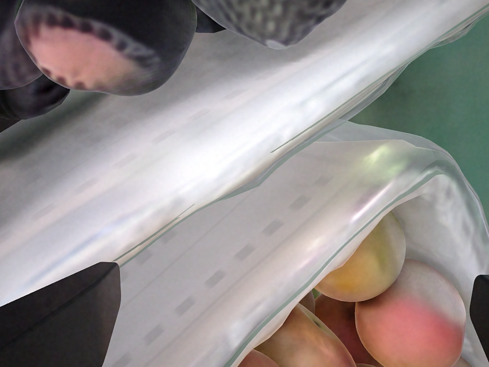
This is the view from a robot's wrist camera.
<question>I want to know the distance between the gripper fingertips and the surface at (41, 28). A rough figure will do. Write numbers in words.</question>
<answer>Seven inches</answer>
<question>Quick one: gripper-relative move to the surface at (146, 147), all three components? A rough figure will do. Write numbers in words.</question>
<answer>Left two inches; up zero inches; forward five inches</answer>
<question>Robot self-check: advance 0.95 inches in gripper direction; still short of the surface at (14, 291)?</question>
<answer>Yes</answer>
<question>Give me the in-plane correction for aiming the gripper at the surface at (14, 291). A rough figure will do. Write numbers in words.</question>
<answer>Left four inches; down one inch</answer>
